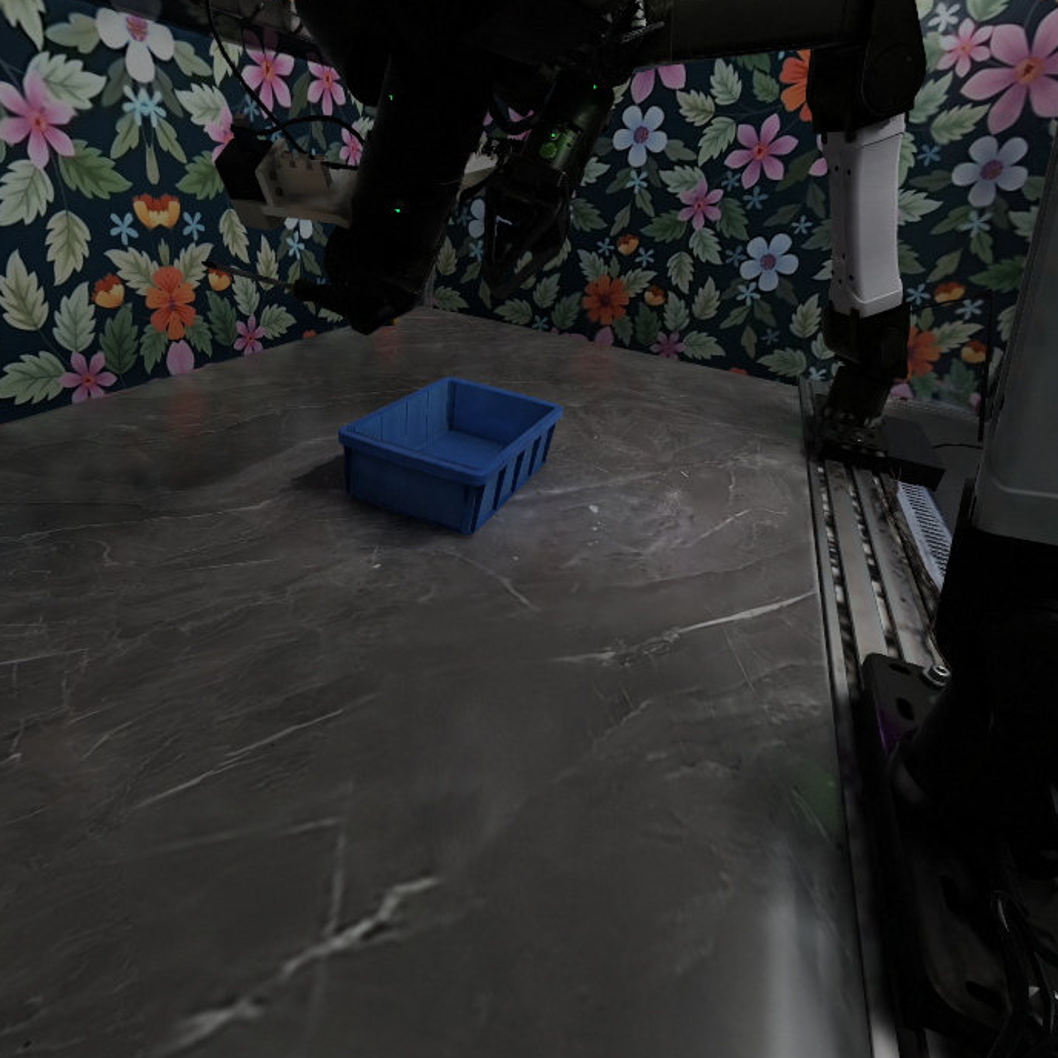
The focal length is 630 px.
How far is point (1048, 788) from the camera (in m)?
0.23
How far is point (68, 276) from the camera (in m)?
0.63
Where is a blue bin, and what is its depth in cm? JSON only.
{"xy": [454, 471], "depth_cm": 46.6}
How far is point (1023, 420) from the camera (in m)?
0.22
